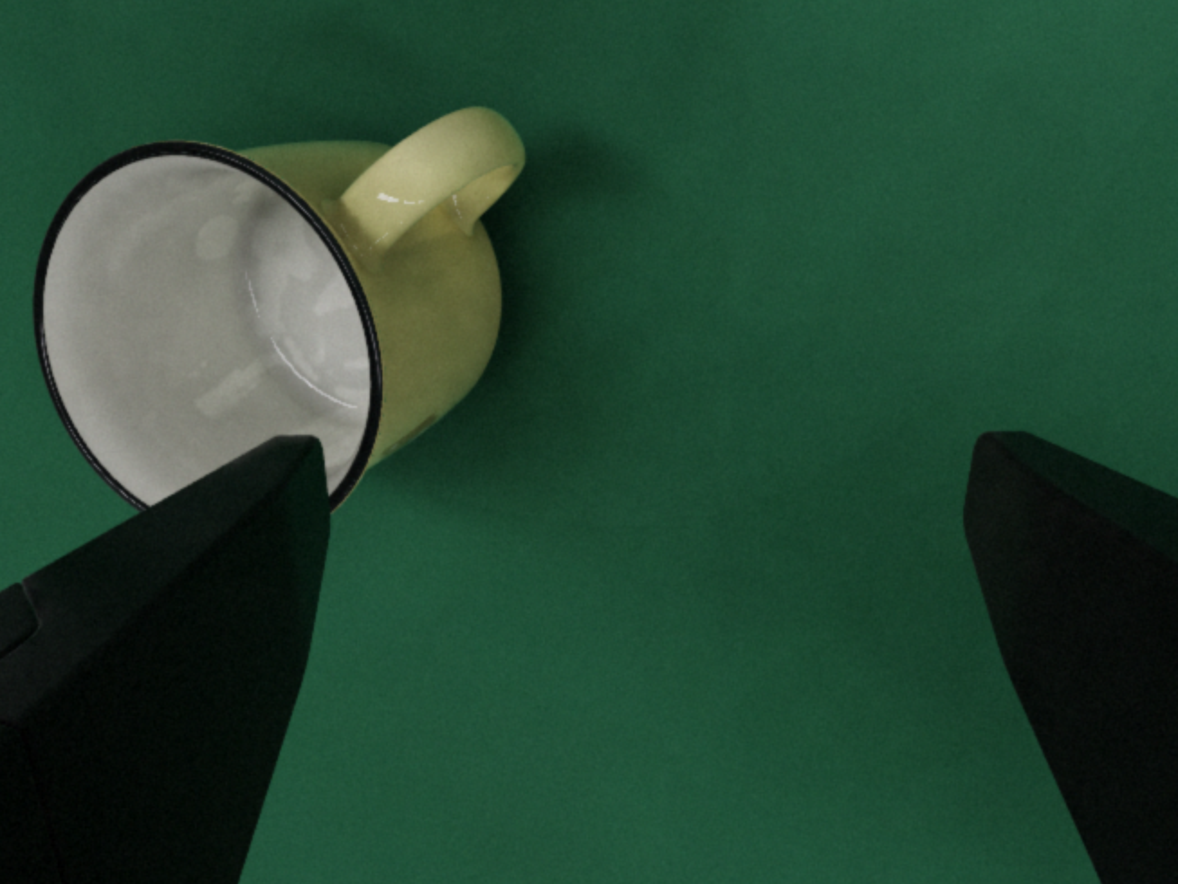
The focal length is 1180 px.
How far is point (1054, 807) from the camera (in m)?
0.317
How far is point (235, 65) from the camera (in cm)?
34.6
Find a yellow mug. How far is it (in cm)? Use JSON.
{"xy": [213, 347], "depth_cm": 33.8}
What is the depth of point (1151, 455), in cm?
28.7
